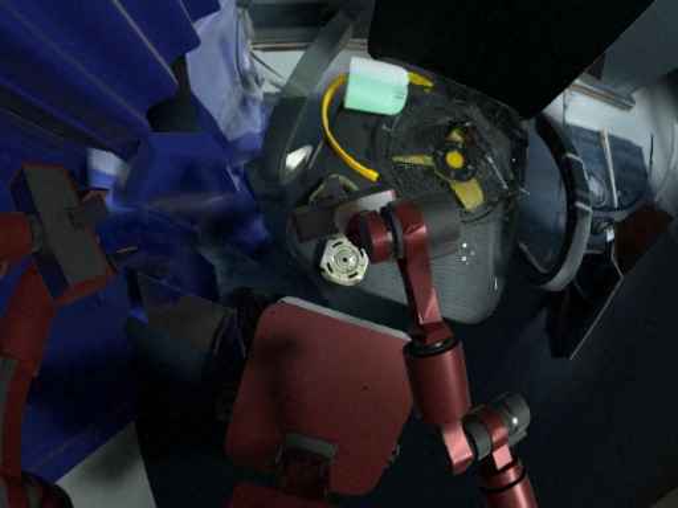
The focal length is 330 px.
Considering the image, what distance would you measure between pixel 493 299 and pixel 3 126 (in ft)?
3.601

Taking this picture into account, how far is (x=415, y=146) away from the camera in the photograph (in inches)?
26.65

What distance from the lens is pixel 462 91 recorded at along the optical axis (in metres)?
0.687

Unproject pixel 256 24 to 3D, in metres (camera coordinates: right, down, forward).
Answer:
(-0.368, -1.023, 1.184)

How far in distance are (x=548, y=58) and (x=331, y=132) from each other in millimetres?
509

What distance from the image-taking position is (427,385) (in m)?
0.339

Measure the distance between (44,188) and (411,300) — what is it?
1.437 ft

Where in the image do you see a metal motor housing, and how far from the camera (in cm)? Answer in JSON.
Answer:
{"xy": [347, 259], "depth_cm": 62.9}

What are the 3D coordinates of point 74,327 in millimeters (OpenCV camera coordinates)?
(-918, 255, 865)

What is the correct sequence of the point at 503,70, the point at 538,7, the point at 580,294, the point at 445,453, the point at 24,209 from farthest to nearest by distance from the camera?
the point at 580,294, the point at 503,70, the point at 538,7, the point at 445,453, the point at 24,209

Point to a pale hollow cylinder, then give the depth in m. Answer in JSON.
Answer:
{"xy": [376, 91], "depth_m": 0.580}

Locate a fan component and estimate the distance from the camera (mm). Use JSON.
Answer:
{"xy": [466, 169], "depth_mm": 648}

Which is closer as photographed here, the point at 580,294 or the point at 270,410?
the point at 270,410

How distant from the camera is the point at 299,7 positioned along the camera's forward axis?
109.3 centimetres

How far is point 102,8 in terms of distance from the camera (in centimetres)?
19.2

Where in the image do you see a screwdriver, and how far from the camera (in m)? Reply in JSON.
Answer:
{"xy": [480, 140], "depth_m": 0.634}

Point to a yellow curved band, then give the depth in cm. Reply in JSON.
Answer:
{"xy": [340, 151], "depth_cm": 65.1}

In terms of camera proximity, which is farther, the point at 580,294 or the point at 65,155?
the point at 580,294

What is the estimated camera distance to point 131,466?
111.0 centimetres

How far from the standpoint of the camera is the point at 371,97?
1.935 ft

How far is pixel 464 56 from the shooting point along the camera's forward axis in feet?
1.993

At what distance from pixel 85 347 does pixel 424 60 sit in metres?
1.439
